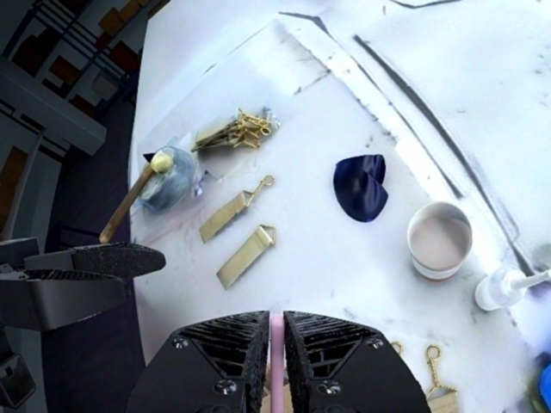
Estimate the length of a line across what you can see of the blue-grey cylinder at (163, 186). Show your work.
Physical size ≈ 14.1 cm
Edges: (153, 212), (180, 148)
Size in pixels = √((180 - 153)² + (212 - 148)²) = 69 px
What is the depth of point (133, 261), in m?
0.19
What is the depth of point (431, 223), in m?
0.26
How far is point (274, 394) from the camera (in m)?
0.10
